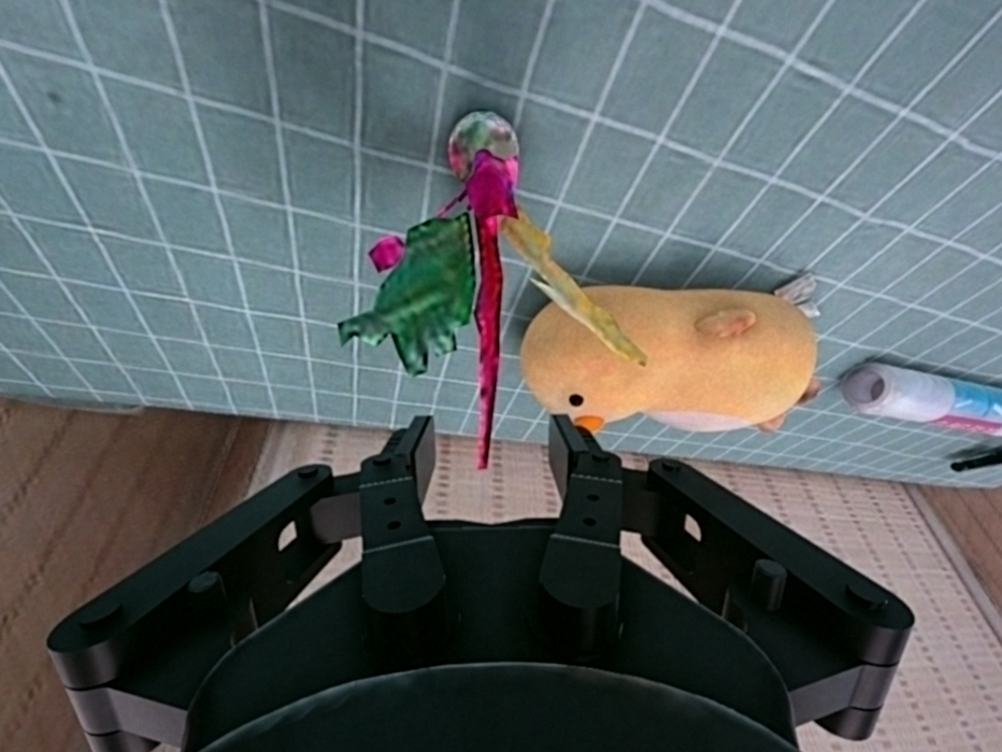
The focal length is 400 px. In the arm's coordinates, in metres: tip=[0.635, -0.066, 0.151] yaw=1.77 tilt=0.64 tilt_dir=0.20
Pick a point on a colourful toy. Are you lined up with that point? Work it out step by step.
Colourful toy: pixel (488, 145)
Going straight down, the gripper lands at: (490, 336)
Error right in the picture ≈ 0.002 m
Error up in the picture ≈ 0.049 m
Picture right, in the arm's axes = (cos(yaw), sin(yaw)) = (cos(1.77), sin(1.77)) = (-0.198, 0.980)
Picture up, in the arm's axes = (-sin(yaw), cos(yaw)) = (-0.980, -0.198)
Move = error right × picture right + error up × picture up = 0.002 × (-0.198, 0.980) + 0.049 × (-0.980, -0.198) = (-0.048, -0.008) m
New position = tip + move = (0.635, -0.066) + (-0.048, -0.008) = (0.587, -0.074) m
Length of the move = √((-0.048)² + (-0.008)²) = 0.049 m
Lined up (within 0.02 m)? 0.049 ≥ 0.02, so no
